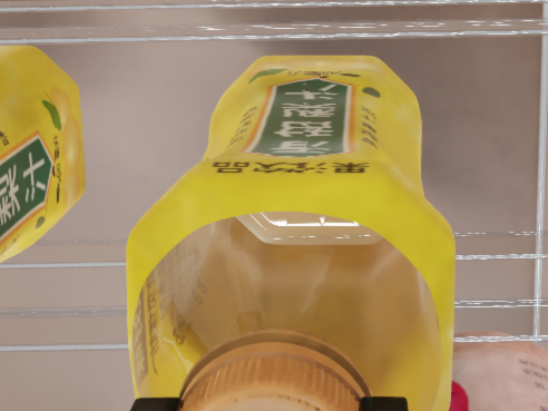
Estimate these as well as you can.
<question>What's the z-distance of the spot at pixel <75, 177> from the camera?</question>
<answer>It's 36.0 cm away.</answer>
<question>Check whether the distance from the camera to the spot at pixel <129, 290> exceeds 9 cm. Answer yes or no.</question>
<answer>Yes.</answer>
<question>When you look at this photo, can you tell me which of the two, the spot at pixel <293, 373> or the spot at pixel <252, 131>, is positioned farther away from the camera that took it?</question>
<answer>That's the spot at pixel <252, 131>.</answer>
<question>Please verify whether the lens is less than 55 cm from the spot at pixel <271, 116>. Answer yes or no.</question>
<answer>Yes.</answer>
